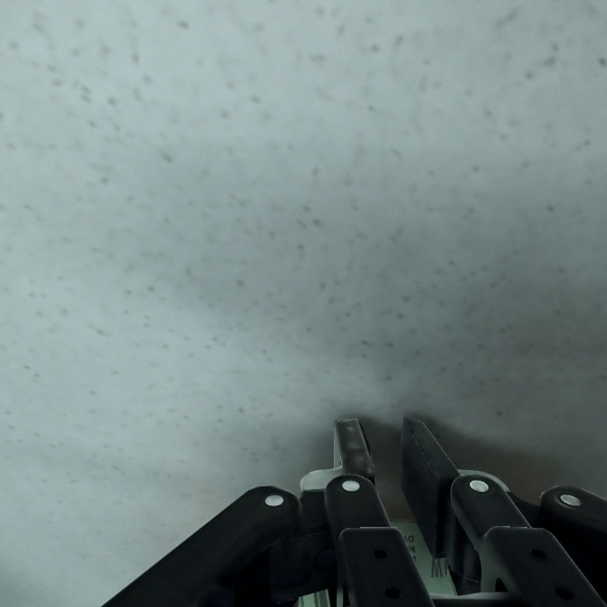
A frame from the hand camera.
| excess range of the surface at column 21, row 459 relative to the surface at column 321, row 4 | 67 mm |
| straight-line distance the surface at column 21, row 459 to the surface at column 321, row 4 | 177 mm |
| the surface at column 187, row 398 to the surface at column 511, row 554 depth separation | 77 mm |
